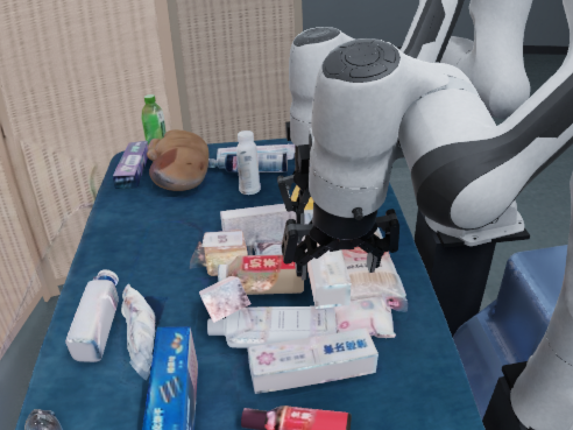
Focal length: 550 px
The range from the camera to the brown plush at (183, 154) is 1275 millimeters.
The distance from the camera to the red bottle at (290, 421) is 714 millimeters.
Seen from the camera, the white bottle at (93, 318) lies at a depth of 872 millimeters.
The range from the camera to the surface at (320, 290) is 826 millimeters.
